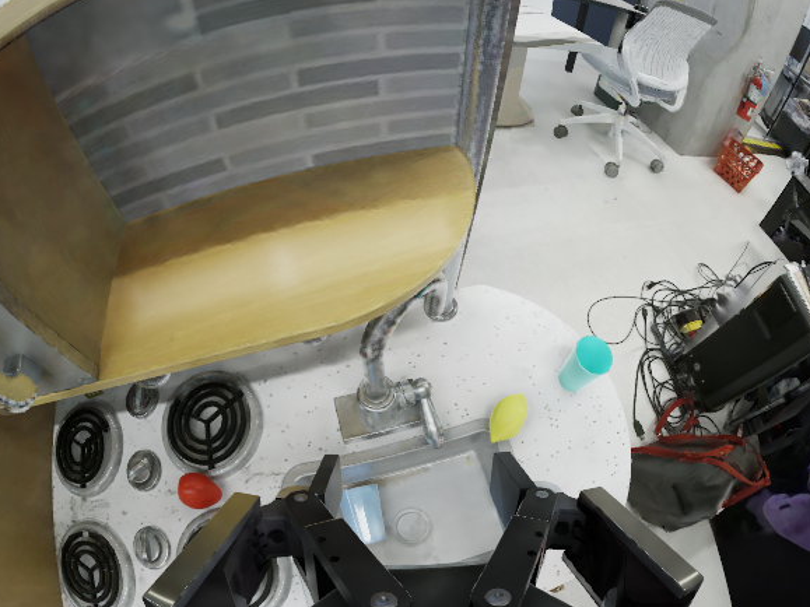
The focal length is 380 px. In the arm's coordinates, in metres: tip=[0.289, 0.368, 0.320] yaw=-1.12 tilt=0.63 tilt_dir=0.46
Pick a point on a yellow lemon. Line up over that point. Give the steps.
Yellow lemon: at (508, 413)
Spot straight below the gripper: (403, 504)
Gap right in the picture ≈ 0.107 m
Gap up in the picture ≈ 0.084 m
Picture right, in the arm's axes = (cos(yaw), sin(yaw)) = (cos(-1.12), sin(-1.12)) = (0.436, -0.900)
Picture up, in the arm's axes = (-sin(yaw), cos(yaw)) = (0.900, 0.436)
Move = gap right × picture right + gap up × picture up = 0.107 × (0.436, -0.900) + 0.084 × (0.900, 0.436) = (0.122, -0.060) m
Target = tip + move = (0.289, 0.368) + (0.122, -0.060) = (0.411, 0.308) m
Distance to move = √(0.122² + (-0.060)²) = 0.136 m
Already lined up (within 0.02 m)? 0.136 ≥ 0.02, so no
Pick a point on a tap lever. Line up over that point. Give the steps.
Tap lever: at (420, 388)
Spot straight below the gripper: (403, 504)
Gap right in the picture ≈ 0.014 m
Gap up in the picture ≈ 0.108 m
Picture right, in the arm's axes = (cos(yaw), sin(yaw)) = (cos(-1.12), sin(-1.12)) = (0.436, -0.900)
Picture up, in the arm's axes = (-sin(yaw), cos(yaw)) = (0.900, 0.436)
Move = gap right × picture right + gap up × picture up = 0.014 × (0.436, -0.900) + 0.108 × (0.900, 0.436) = (0.103, 0.034) m
Target = tip + move = (0.289, 0.368) + (0.103, 0.034) = (0.392, 0.402) m
Distance to move = √(0.103² + 0.034²) = 0.108 m
Already lined up (within 0.02 m)? 0.108 ≥ 0.02, so no
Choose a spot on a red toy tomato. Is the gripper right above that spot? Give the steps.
Red toy tomato: at (196, 488)
Spot straight below the gripper: (403, 504)
Gap right in the picture ≈ -0.214 m
Gap up in the picture ≈ -0.006 m (as if seen from straight overhead; perspective puts the point's pixel above the landing spot)
Picture right, in the arm's axes = (cos(yaw), sin(yaw)) = (cos(-1.12), sin(-1.12)) = (0.436, -0.900)
Picture up, in the arm's axes = (-sin(yaw), cos(yaw)) = (0.900, 0.436)
Move = gap right × picture right + gap up × picture up = -0.214 × (0.436, -0.900) + (-0.006) × (0.900, 0.436) = (-0.099, 0.190) m
Target = tip + move = (0.289, 0.368) + (-0.099, 0.190) = (0.190, 0.558) m
Distance to move = √((-0.099)² + 0.190²) = 0.214 m
Lined up (within 0.02 m)? 0.214 ≥ 0.02, so no
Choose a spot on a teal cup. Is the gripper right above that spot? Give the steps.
Teal cup: at (574, 379)
Spot straight below the gripper: (403, 504)
Gap right in the picture ≈ 0.191 m
Gap up in the picture ≈ 0.119 m
Picture right, in the arm's axes = (cos(yaw), sin(yaw)) = (cos(-1.12), sin(-1.12)) = (0.436, -0.900)
Picture up, in the arm's axes = (-sin(yaw), cos(yaw)) = (0.900, 0.436)
Move = gap right × picture right + gap up × picture up = 0.191 × (0.436, -0.900) + 0.119 × (0.900, 0.436) = (0.190, -0.120) m
Target = tip + move = (0.289, 0.368) + (0.190, -0.120) = (0.479, 0.248) m
Distance to move = √(0.190² + (-0.120)²) = 0.225 m
Lined up (within 0.02 m)? 0.225 ≥ 0.02, so no
